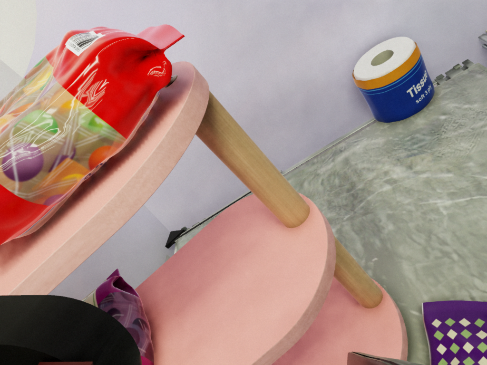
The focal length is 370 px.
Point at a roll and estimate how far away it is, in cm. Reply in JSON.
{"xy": [379, 79], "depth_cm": 56.8}
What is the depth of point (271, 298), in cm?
29.9
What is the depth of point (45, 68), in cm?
24.7
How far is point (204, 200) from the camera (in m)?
0.83
